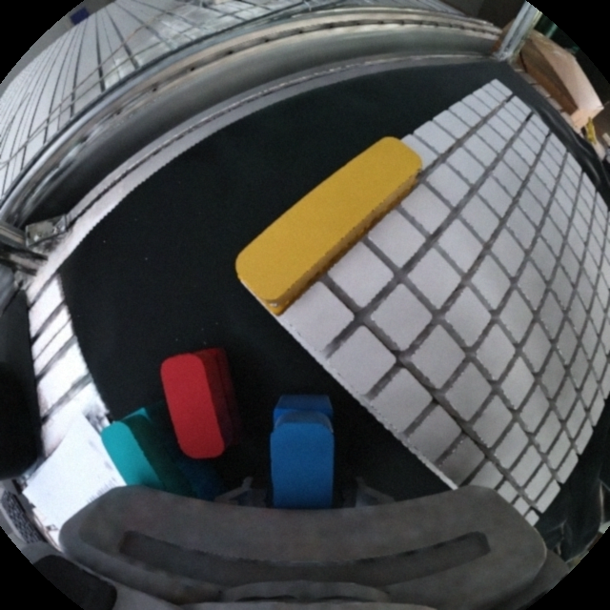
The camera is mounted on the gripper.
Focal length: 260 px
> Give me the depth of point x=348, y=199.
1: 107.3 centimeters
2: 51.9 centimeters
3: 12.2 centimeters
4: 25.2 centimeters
3
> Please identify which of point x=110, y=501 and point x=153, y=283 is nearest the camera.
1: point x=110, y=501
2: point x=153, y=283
1
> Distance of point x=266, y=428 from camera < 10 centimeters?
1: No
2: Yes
1
